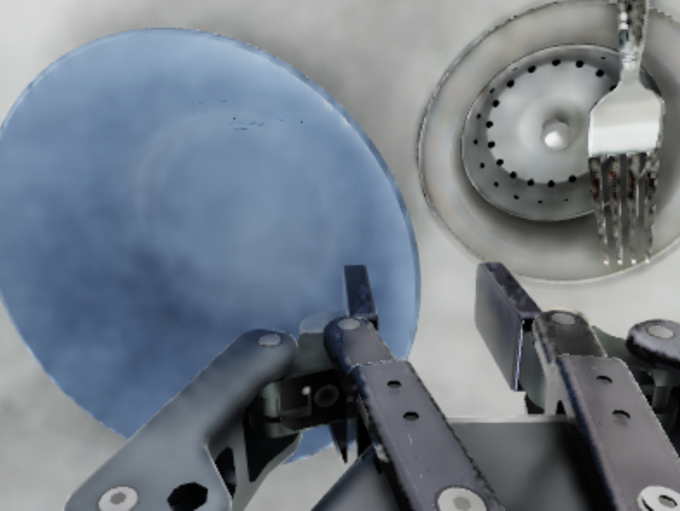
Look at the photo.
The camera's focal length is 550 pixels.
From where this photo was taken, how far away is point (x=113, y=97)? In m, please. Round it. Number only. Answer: 0.21
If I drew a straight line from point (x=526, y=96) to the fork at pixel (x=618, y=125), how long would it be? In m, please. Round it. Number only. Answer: 0.04
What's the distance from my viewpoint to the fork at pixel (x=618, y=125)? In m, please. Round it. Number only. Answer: 0.22
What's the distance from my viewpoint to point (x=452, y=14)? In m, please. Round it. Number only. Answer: 0.21
